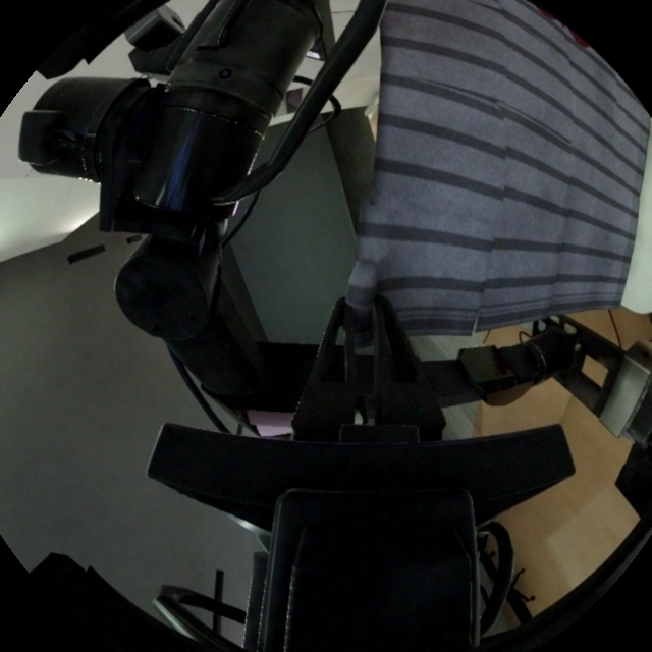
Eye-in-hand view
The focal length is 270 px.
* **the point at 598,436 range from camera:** 748 mm
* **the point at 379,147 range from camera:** 110 mm
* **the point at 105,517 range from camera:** 931 mm
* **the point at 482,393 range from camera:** 297 mm
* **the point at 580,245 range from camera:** 141 mm
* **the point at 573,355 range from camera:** 312 mm
